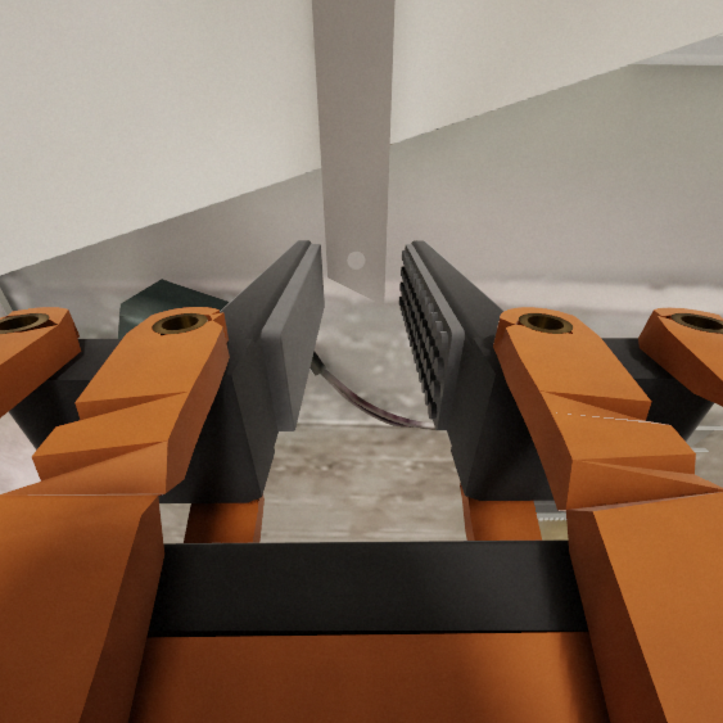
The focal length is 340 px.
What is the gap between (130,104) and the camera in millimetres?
84

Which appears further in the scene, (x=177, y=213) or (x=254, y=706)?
(x=177, y=213)

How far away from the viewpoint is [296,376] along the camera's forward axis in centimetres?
6.2

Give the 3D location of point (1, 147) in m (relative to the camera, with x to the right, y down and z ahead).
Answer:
(-0.090, -0.053, 0.088)

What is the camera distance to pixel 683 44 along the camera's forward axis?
0.258ft

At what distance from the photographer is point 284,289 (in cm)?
6.8

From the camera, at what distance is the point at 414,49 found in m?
0.079

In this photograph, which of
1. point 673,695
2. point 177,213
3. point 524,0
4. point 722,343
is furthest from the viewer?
point 177,213

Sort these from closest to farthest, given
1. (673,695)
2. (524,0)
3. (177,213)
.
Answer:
(673,695) → (524,0) → (177,213)

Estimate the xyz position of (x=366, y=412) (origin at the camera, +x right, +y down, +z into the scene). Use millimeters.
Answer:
(3, 31, 195)

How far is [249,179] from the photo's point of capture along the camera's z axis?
91mm

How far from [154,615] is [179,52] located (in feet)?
0.351

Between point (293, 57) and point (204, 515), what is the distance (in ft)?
0.316

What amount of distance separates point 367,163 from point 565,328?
0.234ft

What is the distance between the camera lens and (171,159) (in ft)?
0.293

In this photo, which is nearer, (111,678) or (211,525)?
(111,678)

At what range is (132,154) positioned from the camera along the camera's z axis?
3.49 inches

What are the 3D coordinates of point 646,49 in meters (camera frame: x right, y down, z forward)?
(0.064, -0.070, 0.079)

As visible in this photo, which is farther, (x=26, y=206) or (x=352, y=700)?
(x=26, y=206)

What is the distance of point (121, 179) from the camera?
0.091 metres

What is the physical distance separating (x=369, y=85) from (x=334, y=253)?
0.127 ft

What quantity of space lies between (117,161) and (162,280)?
2.79 inches

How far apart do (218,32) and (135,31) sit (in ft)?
0.059
